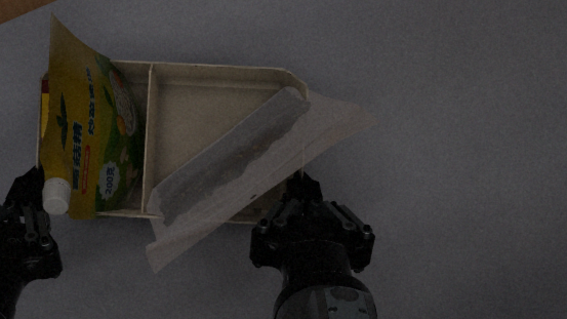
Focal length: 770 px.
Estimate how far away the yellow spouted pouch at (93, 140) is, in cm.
68.7
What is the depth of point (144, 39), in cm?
74.6
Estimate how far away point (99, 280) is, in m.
0.76
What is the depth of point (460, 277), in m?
0.74
